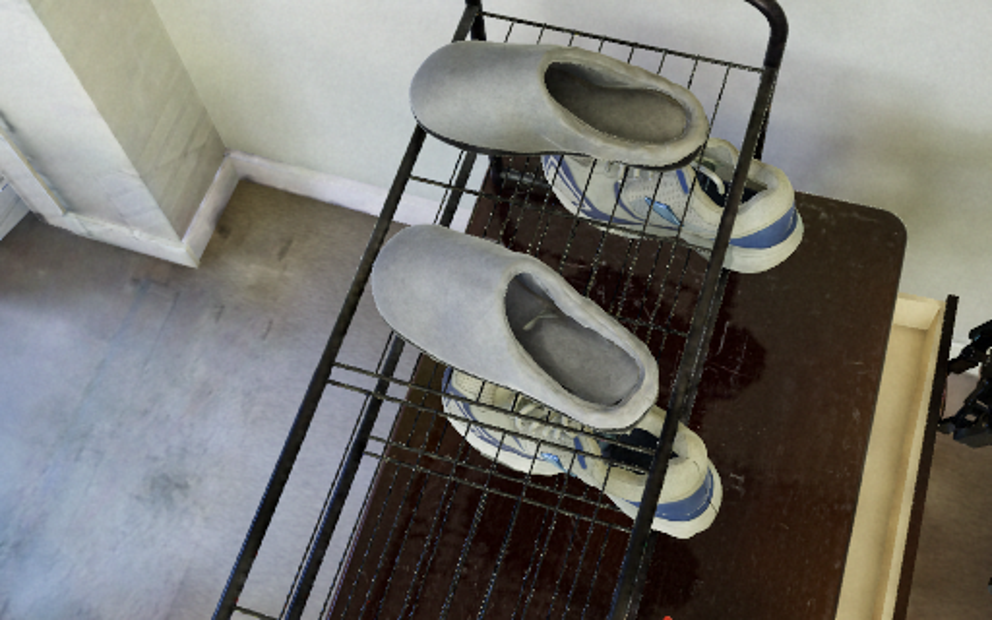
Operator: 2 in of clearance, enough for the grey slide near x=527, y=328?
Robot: no
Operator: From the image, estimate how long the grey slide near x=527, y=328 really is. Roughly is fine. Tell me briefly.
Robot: Approximately 10 in.
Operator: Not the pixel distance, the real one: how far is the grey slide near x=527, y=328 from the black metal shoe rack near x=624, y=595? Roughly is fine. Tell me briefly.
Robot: Close to 9 in.
